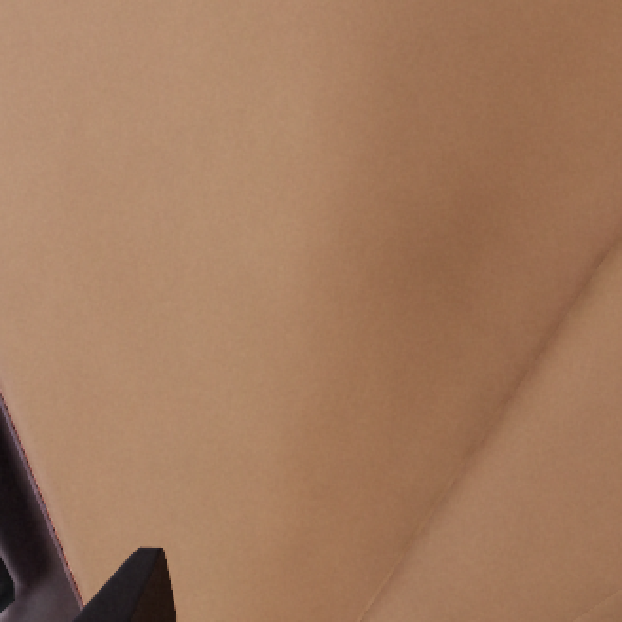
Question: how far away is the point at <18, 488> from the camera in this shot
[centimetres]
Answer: 31.0 centimetres, roughly.

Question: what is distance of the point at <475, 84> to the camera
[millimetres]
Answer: Somewhere near 182 millimetres.

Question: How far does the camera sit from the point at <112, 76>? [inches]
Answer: 10.8 inches or so.

